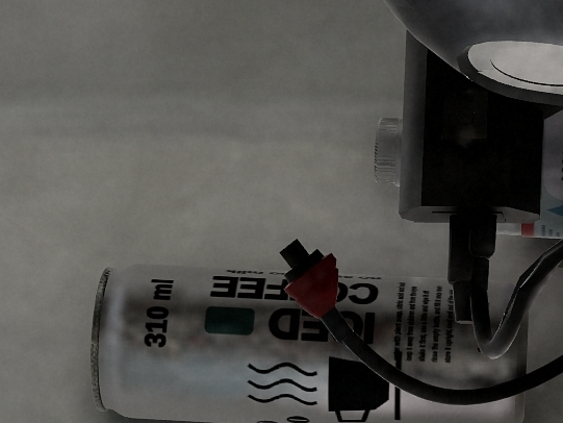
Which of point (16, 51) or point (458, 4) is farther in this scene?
point (16, 51)

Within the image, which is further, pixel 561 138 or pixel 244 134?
pixel 244 134

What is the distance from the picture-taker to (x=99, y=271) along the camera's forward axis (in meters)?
0.95

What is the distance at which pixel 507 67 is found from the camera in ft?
2.07

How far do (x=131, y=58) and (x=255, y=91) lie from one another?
0.175 ft

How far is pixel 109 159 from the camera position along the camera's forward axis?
3.230ft

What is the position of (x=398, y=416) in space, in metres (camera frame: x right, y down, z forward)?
(0.042, 0.074, 0.853)

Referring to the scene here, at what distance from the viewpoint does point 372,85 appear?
3.194ft

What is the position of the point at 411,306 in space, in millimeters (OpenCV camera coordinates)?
(47, 34, 851)

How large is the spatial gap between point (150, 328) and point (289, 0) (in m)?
0.16

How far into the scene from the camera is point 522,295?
25.24 inches

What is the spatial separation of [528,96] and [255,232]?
1.053ft

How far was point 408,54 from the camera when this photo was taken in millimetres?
739

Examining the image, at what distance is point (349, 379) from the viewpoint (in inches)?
33.36

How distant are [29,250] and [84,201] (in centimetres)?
3.3

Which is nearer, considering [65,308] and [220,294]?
[220,294]

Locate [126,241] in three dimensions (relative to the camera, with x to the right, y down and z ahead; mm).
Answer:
(-63, 12, 956)

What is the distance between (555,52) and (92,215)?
15.15 inches

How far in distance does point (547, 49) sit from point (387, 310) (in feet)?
0.83

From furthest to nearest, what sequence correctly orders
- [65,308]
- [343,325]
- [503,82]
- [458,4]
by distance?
[65,308]
[343,325]
[503,82]
[458,4]

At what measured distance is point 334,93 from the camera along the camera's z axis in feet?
3.21

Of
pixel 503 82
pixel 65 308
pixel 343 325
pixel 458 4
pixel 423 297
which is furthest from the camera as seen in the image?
pixel 65 308

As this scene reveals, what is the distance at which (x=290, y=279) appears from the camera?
80.1 centimetres
